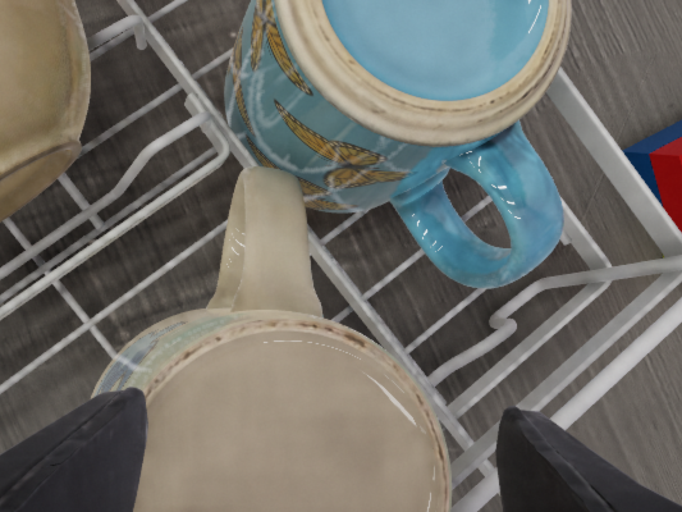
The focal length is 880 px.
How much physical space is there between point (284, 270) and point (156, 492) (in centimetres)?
7.1

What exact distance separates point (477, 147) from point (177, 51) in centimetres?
17.5

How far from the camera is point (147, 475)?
0.581 ft

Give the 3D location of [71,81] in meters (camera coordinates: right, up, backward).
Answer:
(-0.071, 0.046, -0.232)

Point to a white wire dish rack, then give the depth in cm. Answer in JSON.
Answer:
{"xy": [587, 120], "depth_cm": 29.9}

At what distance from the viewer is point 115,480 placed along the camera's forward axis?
13.0 cm

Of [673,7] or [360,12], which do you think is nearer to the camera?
[360,12]

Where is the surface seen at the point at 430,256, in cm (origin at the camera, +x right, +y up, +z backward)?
(3.3, 0.0, -32.3)

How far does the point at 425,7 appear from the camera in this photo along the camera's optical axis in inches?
9.23

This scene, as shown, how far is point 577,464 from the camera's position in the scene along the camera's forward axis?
0.113 meters

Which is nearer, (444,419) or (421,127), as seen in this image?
(421,127)

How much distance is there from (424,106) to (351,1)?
3.4cm

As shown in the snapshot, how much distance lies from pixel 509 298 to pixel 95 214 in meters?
0.190

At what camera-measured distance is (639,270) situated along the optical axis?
32.0 centimetres

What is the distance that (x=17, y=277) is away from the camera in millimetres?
350

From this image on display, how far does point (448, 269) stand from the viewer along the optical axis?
1.038 ft

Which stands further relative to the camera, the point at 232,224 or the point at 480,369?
the point at 480,369

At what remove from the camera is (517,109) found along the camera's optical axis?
0.772ft
